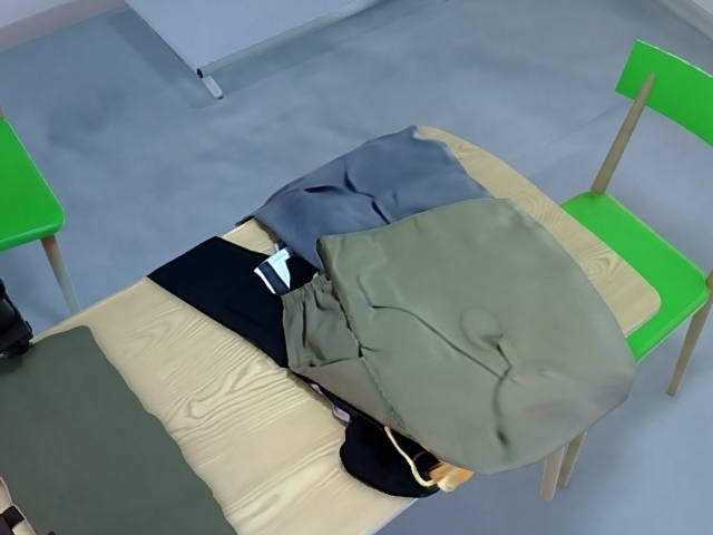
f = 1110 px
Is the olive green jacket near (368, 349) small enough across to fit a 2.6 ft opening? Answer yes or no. yes
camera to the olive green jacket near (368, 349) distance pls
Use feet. 5.7 ft
